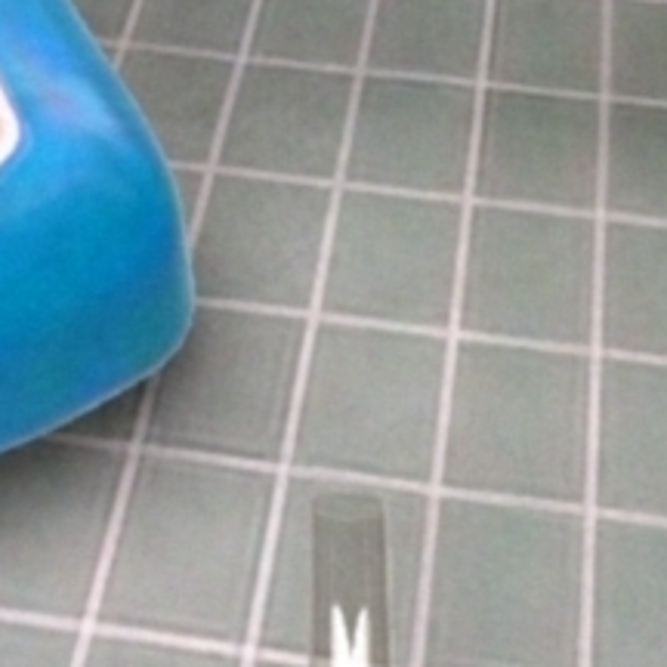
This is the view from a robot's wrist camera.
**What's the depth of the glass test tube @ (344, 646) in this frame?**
16.8 cm

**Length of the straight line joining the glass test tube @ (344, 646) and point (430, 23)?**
21.3 cm

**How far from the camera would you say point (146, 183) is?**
17.5 cm

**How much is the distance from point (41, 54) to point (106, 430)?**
8.7 cm

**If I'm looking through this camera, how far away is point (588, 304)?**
24.1 cm

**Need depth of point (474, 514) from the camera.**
20.5 cm

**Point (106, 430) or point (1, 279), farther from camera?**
point (106, 430)

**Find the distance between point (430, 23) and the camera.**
30.2 cm

